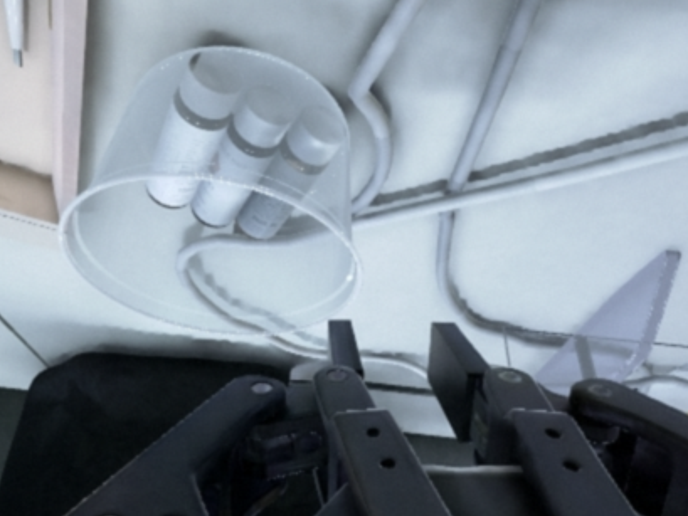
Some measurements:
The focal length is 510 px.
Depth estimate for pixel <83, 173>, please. About 25.8 cm
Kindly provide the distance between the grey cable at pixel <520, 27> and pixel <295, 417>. About 14.7 cm
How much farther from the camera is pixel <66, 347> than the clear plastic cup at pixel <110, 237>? About 25.5 cm
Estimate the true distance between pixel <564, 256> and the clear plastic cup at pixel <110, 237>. About 24.5 cm
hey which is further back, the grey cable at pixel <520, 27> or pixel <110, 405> Pixel <110, 405>
